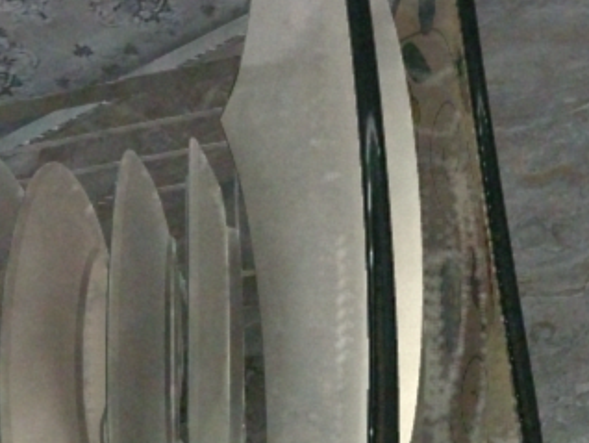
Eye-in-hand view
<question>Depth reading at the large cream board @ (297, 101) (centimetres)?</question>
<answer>24.2</answer>
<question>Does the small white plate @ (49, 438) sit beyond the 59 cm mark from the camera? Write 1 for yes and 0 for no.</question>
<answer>0</answer>
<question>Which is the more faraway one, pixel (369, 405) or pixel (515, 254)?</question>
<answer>pixel (515, 254)</answer>
